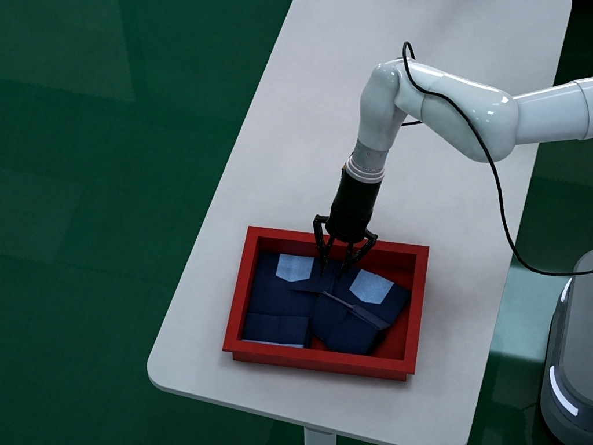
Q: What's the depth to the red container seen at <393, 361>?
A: 251 cm
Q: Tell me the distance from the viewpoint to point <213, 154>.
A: 382 cm
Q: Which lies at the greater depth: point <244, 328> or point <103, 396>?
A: point <103, 396>
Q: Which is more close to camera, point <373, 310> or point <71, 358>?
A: point <373, 310>
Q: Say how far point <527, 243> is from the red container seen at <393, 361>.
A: 121 cm
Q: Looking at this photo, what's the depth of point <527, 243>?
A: 363 cm
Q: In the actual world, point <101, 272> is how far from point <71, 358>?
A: 26 cm
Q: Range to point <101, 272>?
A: 360 cm
